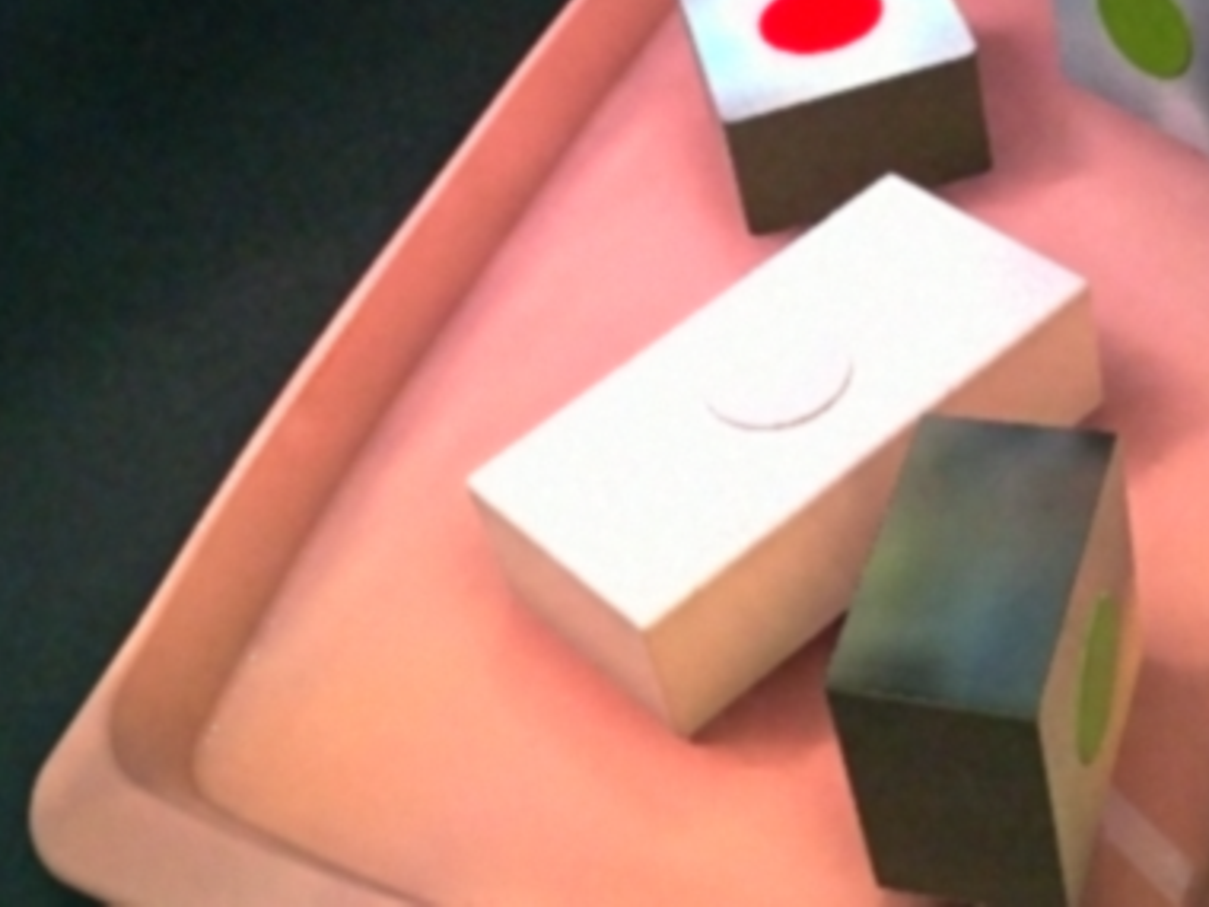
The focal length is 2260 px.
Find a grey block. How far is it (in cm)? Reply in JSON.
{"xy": [1016, 523], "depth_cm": 22.9}
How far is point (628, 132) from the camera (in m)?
0.353
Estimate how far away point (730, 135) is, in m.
0.315
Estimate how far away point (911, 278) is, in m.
0.282
